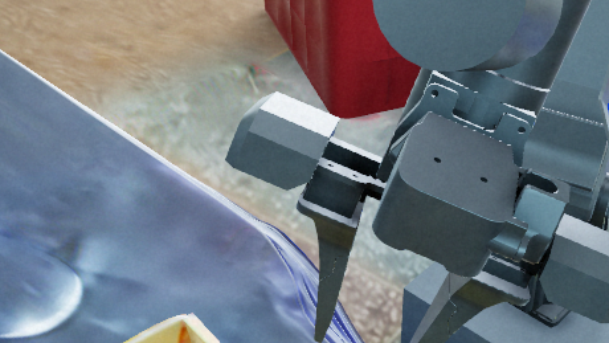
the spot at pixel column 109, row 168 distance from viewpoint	3 feet
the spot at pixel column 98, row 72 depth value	8 feet
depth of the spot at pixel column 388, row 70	7 feet
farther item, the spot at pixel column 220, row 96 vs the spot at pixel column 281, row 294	the spot at pixel column 220, row 96
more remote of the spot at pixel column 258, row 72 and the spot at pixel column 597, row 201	the spot at pixel column 258, row 72
